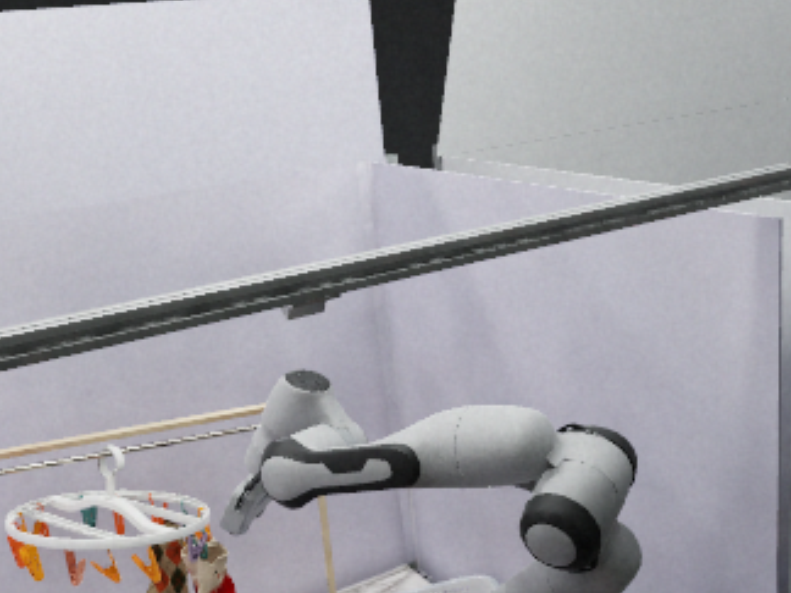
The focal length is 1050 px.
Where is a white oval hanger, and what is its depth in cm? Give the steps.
Position in the image: (23, 550)
Opposite edges: (7, 518), (209, 512)
Span in pixels = √((209 - 7)² + (518 - 512)²) = 202 px
Physical span ≈ 33.0 cm
Distance from the camera = focal length × physical span / span in pixels = 1050 × 33.0 / 202 = 171.5 cm
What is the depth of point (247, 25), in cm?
200.3
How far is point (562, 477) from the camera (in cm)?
132.4
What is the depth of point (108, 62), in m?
1.879
